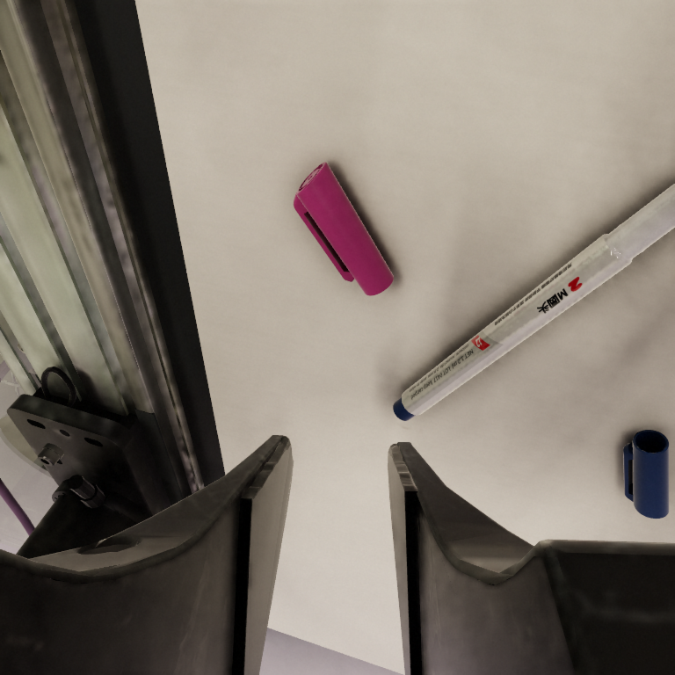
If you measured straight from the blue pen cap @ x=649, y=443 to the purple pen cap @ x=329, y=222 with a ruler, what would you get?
0.141 m.
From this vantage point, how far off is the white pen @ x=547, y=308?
0.143 m.
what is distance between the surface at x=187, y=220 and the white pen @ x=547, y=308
0.120 m.
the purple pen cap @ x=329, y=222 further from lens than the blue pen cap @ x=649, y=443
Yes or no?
No.
